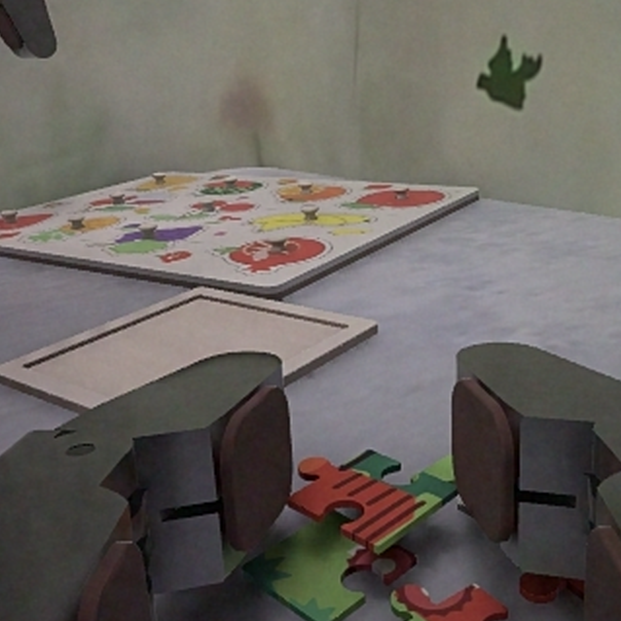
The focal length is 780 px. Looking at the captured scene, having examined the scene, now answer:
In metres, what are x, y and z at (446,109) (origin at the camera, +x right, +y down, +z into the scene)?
(0.098, -0.144, 0.557)

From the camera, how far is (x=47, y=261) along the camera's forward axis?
463 mm

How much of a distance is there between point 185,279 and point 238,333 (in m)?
0.082

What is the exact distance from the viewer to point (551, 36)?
480 mm

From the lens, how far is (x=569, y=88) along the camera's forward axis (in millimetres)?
480

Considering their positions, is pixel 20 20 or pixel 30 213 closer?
pixel 20 20

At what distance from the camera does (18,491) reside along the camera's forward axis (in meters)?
0.123

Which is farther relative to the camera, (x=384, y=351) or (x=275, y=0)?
(x=275, y=0)

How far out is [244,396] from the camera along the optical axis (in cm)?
16.1

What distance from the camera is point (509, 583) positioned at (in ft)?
0.554

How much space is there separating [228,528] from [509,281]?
240mm

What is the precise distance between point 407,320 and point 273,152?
45.5 centimetres

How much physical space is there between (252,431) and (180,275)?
0.813ft

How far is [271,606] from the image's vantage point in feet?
0.563

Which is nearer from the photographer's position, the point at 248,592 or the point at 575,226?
the point at 248,592

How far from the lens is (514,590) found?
16.6cm

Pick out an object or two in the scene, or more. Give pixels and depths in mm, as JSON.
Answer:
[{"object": "fruit peg puzzle board", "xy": [71, 254], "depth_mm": 454}]

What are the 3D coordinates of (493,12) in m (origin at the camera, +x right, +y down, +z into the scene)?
(0.120, -0.196, 0.506)
